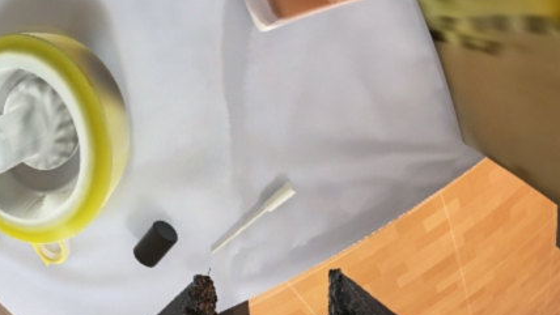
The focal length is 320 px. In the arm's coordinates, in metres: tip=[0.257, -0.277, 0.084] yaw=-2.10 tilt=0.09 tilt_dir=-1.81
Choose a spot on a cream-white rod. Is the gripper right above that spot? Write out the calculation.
Cream-white rod: pixel (274, 203)
Going straight down, the gripper lands at: (251, 175)
Offset right in the image: about 0.013 m
Offset up in the image: about -0.016 m
Image right, in the arm's axes = (cos(yaw), sin(yaw)) = (cos(-2.10), sin(-2.10)) = (-0.505, -0.863)
Image up, in the arm's axes = (-sin(yaw), cos(yaw)) = (0.863, -0.505)
Move = offset right * image right + offset up * image up = 0.013 * (-0.505, -0.863) + (-0.016) * (0.863, -0.505) = (-0.020, -0.003) m
New position = tip + move = (0.257, -0.277) + (-0.020, -0.003) = (0.237, -0.280) m
Distance to move = sqrt((-0.020)^2 + (-0.003)^2) = 0.02022 m
Lined up (within 0.02 m)? 0.02022 >= 0.02, so no
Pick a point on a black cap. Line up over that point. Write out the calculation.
Black cap: pixel (145, 247)
Going straight down, the gripper lands at: (251, 175)
Offset right in the image: about -0.065 m
Offset up in the image: about -0.036 m
Image right, in the arm's axes = (cos(yaw), sin(yaw)) = (cos(-2.10), sin(-2.10)) = (-0.505, -0.863)
Image up, in the arm's axes = (-sin(yaw), cos(yaw)) = (0.863, -0.505)
Move = offset right * image right + offset up * image up = -0.065 * (-0.505, -0.863) + (-0.036) * (0.863, -0.505) = (0.002, 0.074) m
New position = tip + move = (0.257, -0.277) + (0.002, 0.074) = (0.259, -0.203) m
Distance to move = sqrt(0.002^2 + 0.074^2) = 0.074 m
Lined up already (within 0.02 m)? 0.074 >= 0.02, so no
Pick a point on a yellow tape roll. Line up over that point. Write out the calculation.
Yellow tape roll: pixel (0, 196)
Going straight down, the gripper lands at: (251, 175)
Offset right in the image: about -0.152 m
Offset up in the image: about 0.006 m, after correcting for the viewing angle (in raw pixels, the point is below the landing spot)
Image right, in the arm's axes = (cos(yaw), sin(yaw)) = (cos(-2.10), sin(-2.10)) = (-0.505, -0.863)
Image up, in the arm's axes = (-sin(yaw), cos(yaw)) = (0.863, -0.505)
Move = offset right * image right + offset up * image up = -0.152 * (-0.505, -0.863) + 0.006 * (0.863, -0.505) = (0.082, 0.128) m
New position = tip + move = (0.257, -0.277) + (0.082, 0.128) = (0.339, -0.149) m
Distance to move = sqrt(0.082^2 + 0.128^2) = 0.152 m
Lined up already (within 0.02 m)? 0.152 >= 0.02, so no
